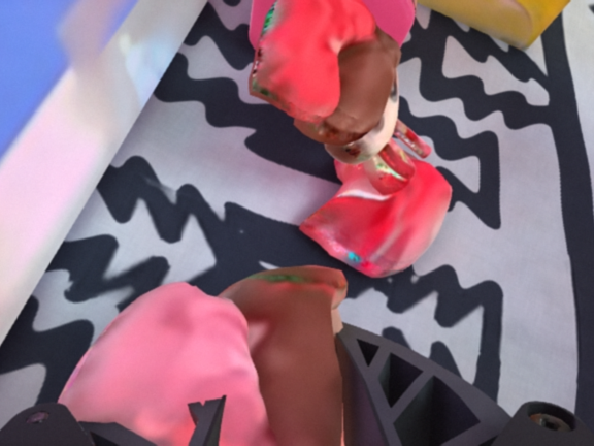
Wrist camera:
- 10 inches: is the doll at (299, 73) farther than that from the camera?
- no
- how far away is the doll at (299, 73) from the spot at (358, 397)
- 3.6 inches
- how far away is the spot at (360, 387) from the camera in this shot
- 3.2 inches
